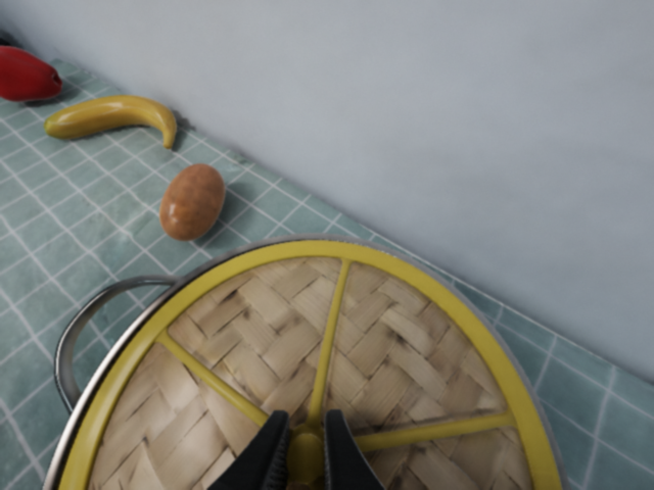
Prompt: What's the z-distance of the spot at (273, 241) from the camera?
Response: ~8 in

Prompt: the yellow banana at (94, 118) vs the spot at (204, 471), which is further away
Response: The yellow banana at (94, 118)

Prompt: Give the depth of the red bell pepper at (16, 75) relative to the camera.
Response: ~15 in

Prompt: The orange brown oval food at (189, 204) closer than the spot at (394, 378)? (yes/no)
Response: No

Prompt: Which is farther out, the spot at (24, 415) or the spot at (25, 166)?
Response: The spot at (25, 166)

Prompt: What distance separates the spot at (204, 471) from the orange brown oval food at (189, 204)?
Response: ~9 in

